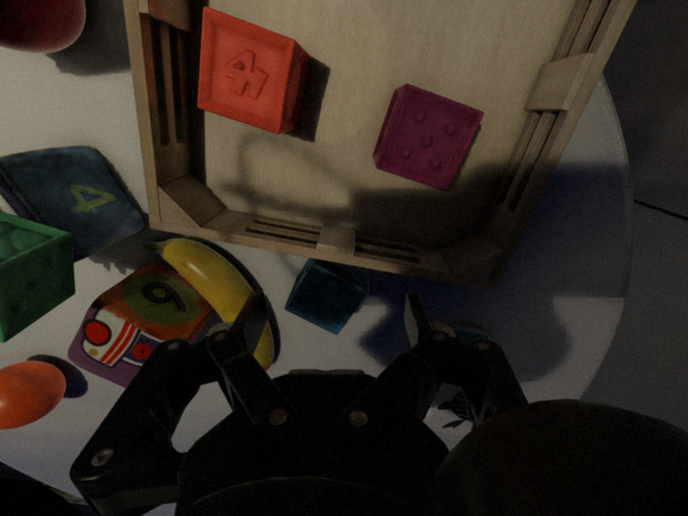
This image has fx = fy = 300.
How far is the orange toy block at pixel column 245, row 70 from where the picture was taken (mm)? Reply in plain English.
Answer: About 180 mm.
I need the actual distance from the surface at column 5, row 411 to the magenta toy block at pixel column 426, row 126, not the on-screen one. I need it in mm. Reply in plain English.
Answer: 491 mm or so.
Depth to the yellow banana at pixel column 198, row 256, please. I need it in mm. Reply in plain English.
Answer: The depth is 269 mm.
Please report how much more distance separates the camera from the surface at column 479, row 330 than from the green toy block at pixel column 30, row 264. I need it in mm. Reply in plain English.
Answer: 131 mm more distance.
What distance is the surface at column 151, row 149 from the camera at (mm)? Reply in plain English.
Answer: About 206 mm.
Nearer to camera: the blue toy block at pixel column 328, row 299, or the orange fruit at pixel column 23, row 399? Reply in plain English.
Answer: The blue toy block sits closer.
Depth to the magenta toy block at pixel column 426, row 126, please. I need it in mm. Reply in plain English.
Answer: About 191 mm.
